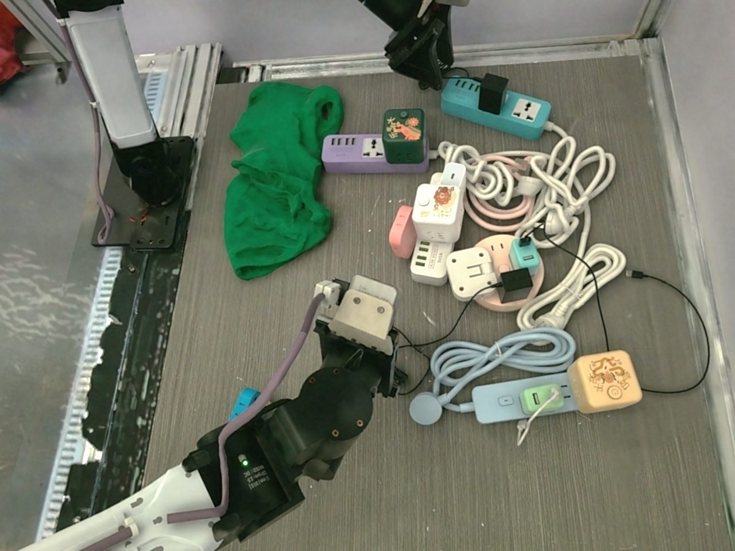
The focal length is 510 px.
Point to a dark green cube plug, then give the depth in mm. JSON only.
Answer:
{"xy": [407, 136], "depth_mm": 697}

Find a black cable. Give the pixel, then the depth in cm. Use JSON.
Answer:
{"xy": [567, 251], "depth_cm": 55.7}

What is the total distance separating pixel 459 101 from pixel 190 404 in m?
0.587

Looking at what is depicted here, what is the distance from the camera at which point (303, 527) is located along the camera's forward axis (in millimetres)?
627

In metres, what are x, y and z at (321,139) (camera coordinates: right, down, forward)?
(-0.073, -0.214, 0.809)

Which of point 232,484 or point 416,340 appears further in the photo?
point 416,340

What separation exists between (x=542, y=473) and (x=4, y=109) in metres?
1.090

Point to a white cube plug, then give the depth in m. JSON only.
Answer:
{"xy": [436, 224], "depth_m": 0.648}

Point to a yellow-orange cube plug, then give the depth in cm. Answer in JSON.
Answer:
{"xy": [594, 372], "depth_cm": 55.9}

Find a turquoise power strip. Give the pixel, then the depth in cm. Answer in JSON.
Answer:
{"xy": [517, 115], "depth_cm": 75.9}

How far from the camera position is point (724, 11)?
0.643 m

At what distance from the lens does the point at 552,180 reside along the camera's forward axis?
68.4 centimetres

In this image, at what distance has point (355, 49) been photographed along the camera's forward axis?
939 mm

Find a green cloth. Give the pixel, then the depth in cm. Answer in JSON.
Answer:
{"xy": [284, 197], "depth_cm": 75.1}

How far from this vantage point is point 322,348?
500mm

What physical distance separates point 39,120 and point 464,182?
0.774 metres

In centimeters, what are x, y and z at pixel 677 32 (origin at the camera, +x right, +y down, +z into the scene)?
(46.6, -36.5, 77.2)

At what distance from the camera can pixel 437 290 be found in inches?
27.93

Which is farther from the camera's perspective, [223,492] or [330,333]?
[330,333]

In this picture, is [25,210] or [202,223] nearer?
[202,223]

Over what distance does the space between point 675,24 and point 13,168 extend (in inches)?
43.60

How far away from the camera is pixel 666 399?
24.38 inches

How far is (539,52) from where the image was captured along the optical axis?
33.23 inches
